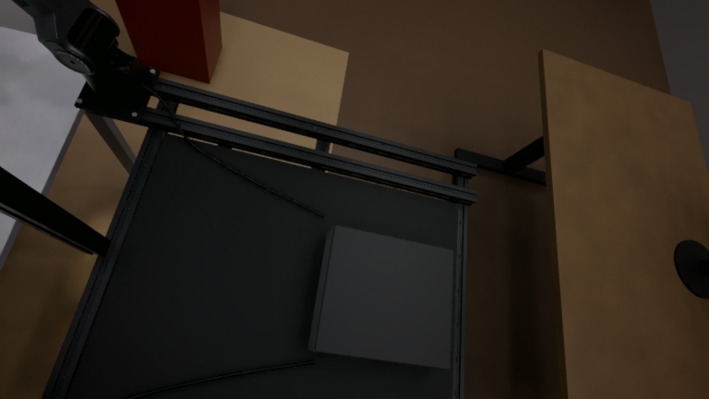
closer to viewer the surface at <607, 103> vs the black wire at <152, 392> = black wire at <152, 392>
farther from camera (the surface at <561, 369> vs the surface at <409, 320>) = surface at <561, 369>
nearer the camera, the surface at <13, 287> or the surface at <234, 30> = surface at <13, 287>
